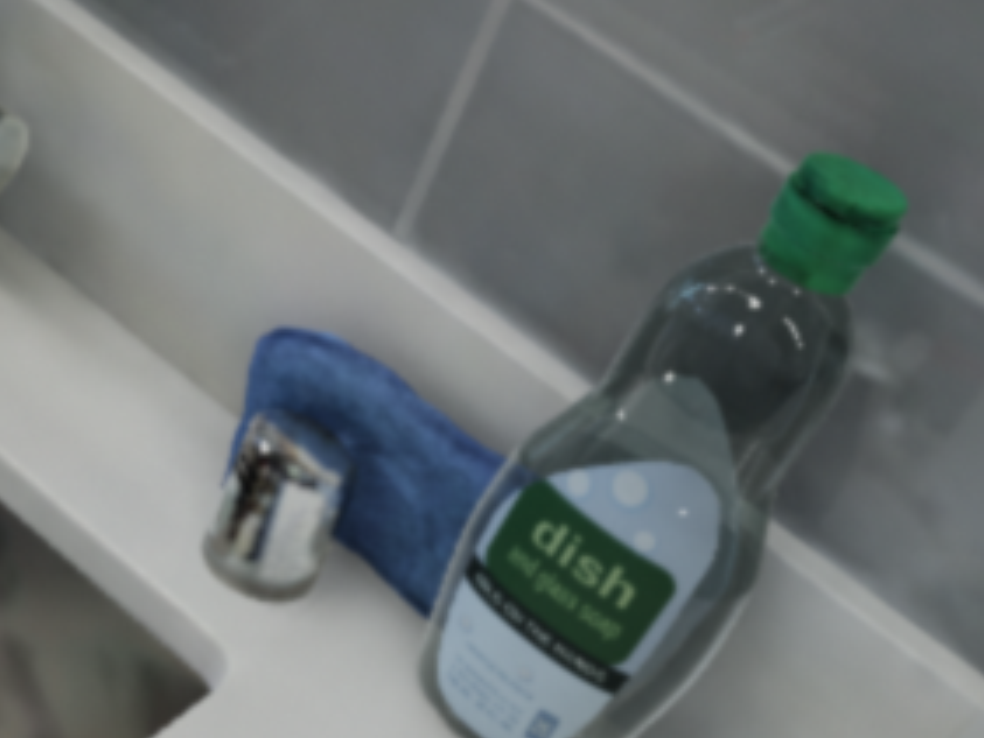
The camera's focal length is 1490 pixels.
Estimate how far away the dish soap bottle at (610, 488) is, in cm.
44.4
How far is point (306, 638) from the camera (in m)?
0.51
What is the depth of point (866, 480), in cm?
46.0
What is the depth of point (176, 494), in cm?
53.6
